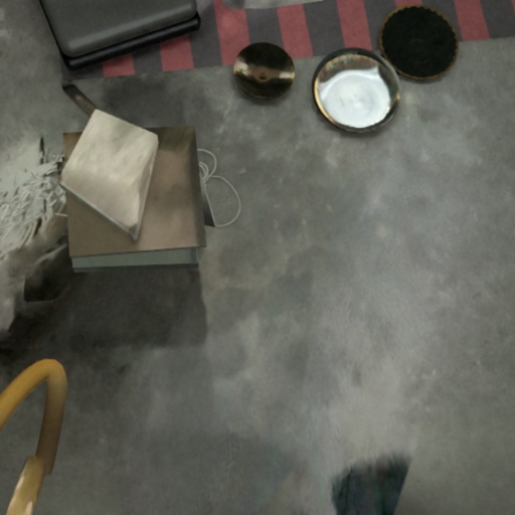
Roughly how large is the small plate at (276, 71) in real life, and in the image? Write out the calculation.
Real size ≈ 21.6 cm
Opposite edges: (233, 70), (294, 70)
Apparent size = 294 - 233 = 61 px
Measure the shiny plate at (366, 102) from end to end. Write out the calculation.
Real size ≈ 30.5 cm
Opposite edges: (315, 93), (399, 93)
Apparent size = 399 - 315 = 84 px
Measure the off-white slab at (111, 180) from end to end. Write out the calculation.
Real size ≈ 27.8 cm
Opposite edges: (95, 213), (138, 126)
Apparent size = √((138 - 95)² + (213 - 126)²) = 97 px
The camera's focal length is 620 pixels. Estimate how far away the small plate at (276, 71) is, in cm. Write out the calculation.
Distance from the camera = focal length · real size / apparent size = 620 · 21.6 / 61 = 219.5 cm
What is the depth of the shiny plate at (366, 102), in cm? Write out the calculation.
Distance from the camera = focal length · real size / apparent size = 620 · 30.5 / 84 = 225.1 cm
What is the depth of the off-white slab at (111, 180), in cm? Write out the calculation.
Distance from the camera = focal length · real size / apparent size = 620 · 27.8 / 97 = 177.7 cm
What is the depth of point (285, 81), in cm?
216.5
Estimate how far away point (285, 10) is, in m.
2.273
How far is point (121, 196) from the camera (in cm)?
170.7
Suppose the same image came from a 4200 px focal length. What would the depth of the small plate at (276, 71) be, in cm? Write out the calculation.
Distance from the camera = focal length · real size / apparent size = 4200 · 21.6 / 61 = 1487.2 cm
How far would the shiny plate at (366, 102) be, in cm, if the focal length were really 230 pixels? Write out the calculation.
Distance from the camera = focal length · real size / apparent size = 230 · 30.5 / 84 = 83.5 cm
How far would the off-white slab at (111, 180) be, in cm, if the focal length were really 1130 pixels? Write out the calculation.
Distance from the camera = focal length · real size / apparent size = 1130 · 27.8 / 97 = 323.9 cm
